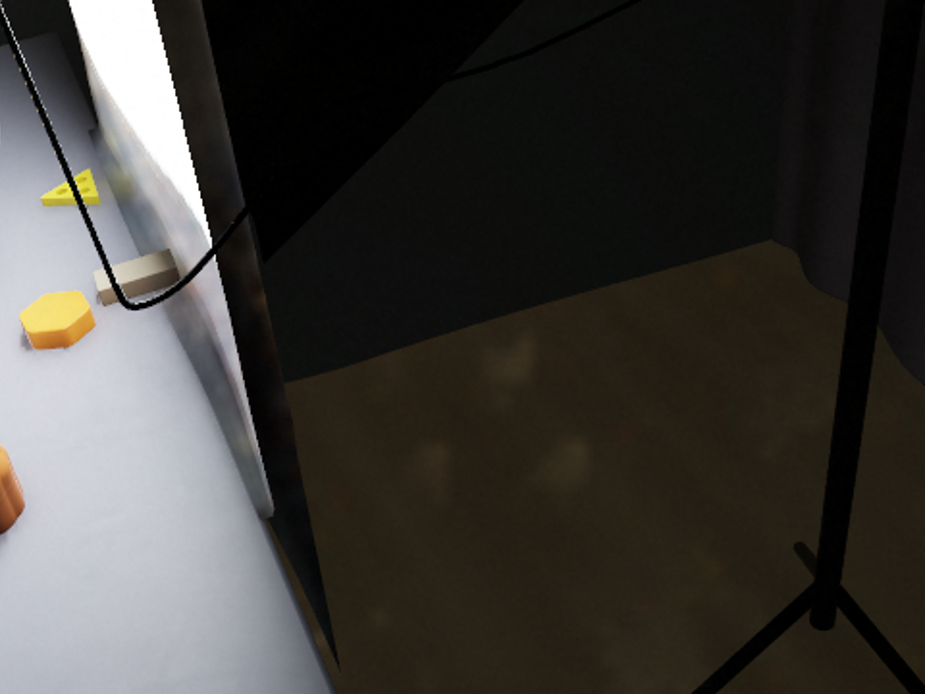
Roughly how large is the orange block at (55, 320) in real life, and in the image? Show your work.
True span: about 4.8 cm
Edge pixels: (25, 333), (90, 307)
Span in pixels = sqrt((90 - 25)^2 + (333 - 307)^2) = 70 px
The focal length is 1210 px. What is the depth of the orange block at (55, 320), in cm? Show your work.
Distance from the camera = focal length * true span / span in pixels = 1210 * 4.8 / 70 = 83.0 cm
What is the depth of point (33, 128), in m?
1.125
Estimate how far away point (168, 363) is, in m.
0.799
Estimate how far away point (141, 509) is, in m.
0.693
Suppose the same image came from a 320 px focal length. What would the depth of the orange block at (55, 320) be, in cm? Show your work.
Distance from the camera = focal length * true span / span in pixels = 320 * 4.8 / 70 = 21.9 cm
